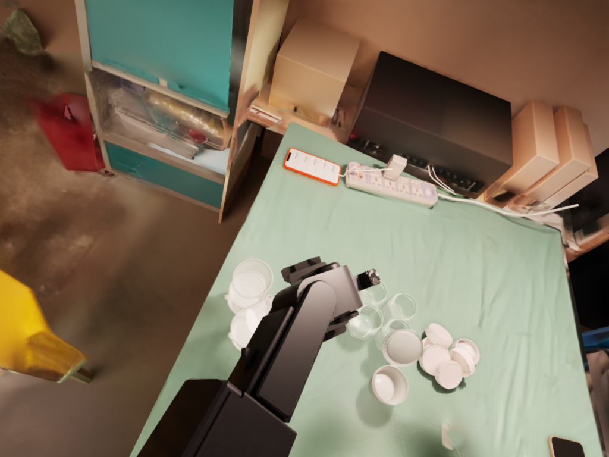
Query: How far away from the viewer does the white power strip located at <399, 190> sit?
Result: Around 962mm
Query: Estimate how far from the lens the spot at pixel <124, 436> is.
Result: Around 1056mm
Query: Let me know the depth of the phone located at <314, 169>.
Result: Around 962mm
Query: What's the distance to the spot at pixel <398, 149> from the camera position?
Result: Around 1041mm
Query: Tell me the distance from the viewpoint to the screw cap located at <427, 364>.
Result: Around 752mm
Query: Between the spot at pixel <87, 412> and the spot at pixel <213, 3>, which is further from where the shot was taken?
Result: The spot at pixel <87, 412>
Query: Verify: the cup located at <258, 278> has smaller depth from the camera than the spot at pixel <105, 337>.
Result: Yes
